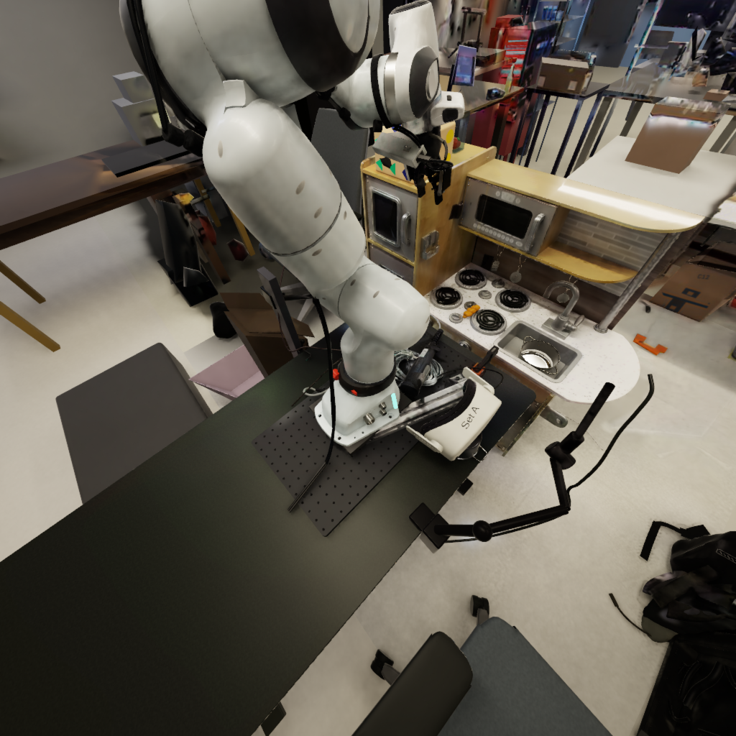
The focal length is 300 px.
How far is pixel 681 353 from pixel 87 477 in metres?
3.001

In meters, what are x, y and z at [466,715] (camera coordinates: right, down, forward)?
(0.207, 0.728, 0.639)

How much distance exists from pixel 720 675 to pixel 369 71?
1737mm

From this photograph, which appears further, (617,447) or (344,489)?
(617,447)

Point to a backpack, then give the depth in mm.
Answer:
[685,594], 1008 mm

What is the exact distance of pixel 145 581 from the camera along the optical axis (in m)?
0.628

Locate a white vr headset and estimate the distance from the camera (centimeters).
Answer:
(454, 422), 62.6 centimeters

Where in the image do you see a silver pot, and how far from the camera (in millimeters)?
[528, 353], 1159 millimeters

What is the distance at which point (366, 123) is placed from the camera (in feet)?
1.903

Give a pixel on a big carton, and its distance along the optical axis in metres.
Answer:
(713,287), 1.693 metres

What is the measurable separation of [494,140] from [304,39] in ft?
7.548

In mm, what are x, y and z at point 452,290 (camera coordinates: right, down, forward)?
(353, -323, 1276)

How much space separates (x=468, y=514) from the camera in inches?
51.19

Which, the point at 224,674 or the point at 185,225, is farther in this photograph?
the point at 185,225

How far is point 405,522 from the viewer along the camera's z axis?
662 mm

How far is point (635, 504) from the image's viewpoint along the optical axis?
50.44 inches

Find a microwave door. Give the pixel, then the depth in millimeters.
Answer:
(534, 220), 919 millimeters

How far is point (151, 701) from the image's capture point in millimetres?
524

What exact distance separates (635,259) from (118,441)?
206.5 centimetres

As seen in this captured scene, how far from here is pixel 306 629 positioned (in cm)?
56.6

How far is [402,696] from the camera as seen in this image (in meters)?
0.531

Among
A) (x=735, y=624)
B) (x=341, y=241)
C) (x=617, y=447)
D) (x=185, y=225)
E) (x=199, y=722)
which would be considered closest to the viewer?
(x=341, y=241)
